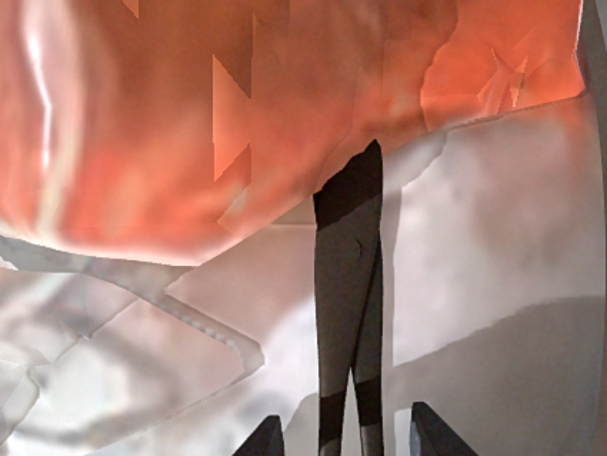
> Give me the side offset to point (x=533, y=9), measured from the fingertips. (Unit: centimeters)
5.4 cm right
> how much do i slide the jaws over and up or down so they're lined up on point (x=323, y=22)
(Unit: centimeters)
0.5 cm left and 9.2 cm up
> would 2 cm of forward travel leave the gripper short of the scissors @ (x=346, y=195)
(yes/no)
yes
